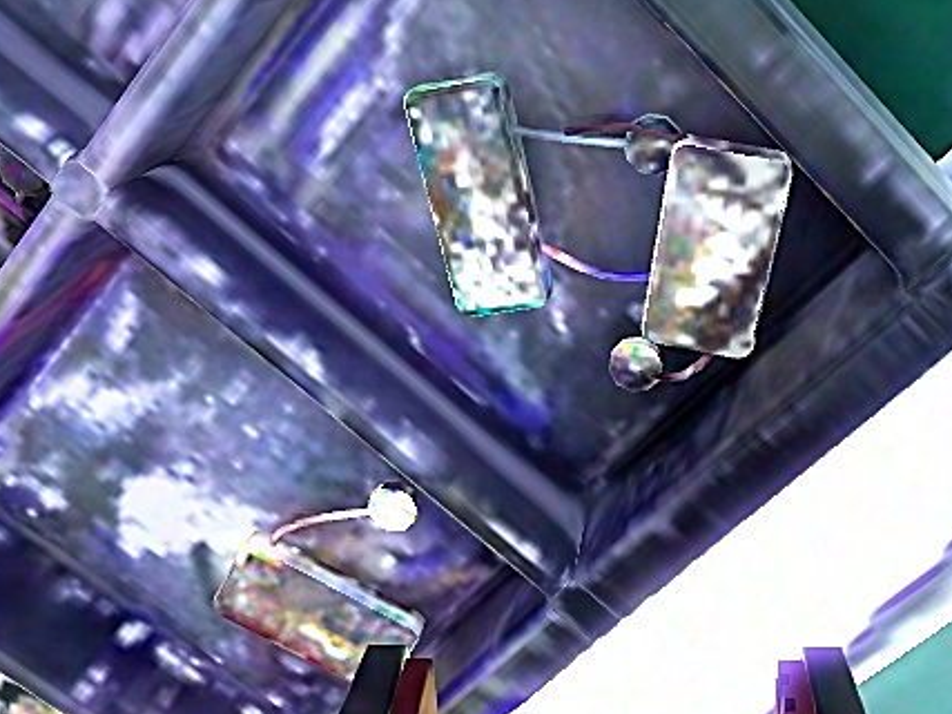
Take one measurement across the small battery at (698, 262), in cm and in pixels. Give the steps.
Actual span: about 3.0 cm
Endpoints: (675, 134), (716, 354)
Apparent span = sqrt((716 - 675)^2 + (354 - 134)^2) = 224 px
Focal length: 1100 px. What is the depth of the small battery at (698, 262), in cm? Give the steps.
Distance = focal length * actual span / apparent span = 1100 * 3.0 / 224 = 14.7 cm
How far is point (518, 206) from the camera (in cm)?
14.3
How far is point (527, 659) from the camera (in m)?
0.157
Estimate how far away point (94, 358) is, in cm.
16.3
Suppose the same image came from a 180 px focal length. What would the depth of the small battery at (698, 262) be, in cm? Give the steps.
Distance = focal length * actual span / apparent span = 180 * 3.0 / 224 = 2.4 cm
